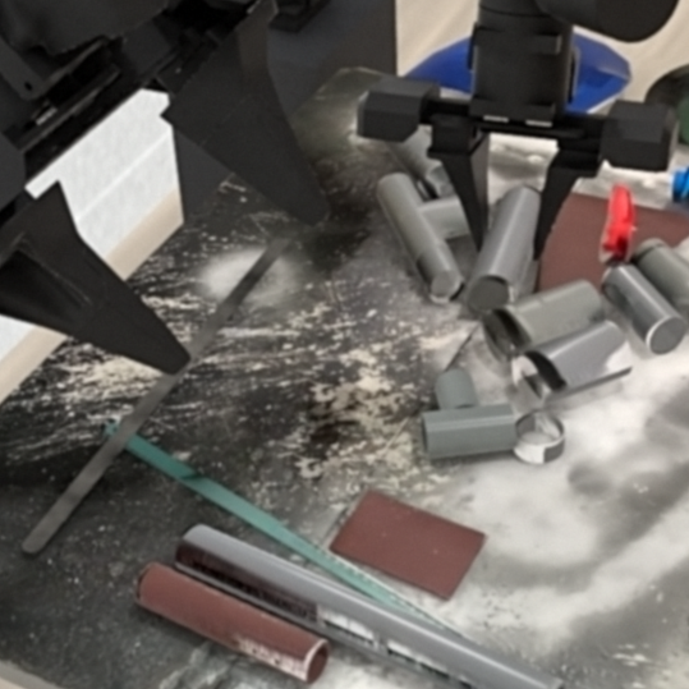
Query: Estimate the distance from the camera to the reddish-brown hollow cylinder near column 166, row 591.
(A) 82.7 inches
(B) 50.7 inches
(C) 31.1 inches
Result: C
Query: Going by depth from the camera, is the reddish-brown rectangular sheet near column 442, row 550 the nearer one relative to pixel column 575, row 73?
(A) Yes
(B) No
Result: A
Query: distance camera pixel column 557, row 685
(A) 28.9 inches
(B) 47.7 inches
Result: A
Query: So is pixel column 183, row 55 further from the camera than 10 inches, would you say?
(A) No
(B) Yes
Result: B
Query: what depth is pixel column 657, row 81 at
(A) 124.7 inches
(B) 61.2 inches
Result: B
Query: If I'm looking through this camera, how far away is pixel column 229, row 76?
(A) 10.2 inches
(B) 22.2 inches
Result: B
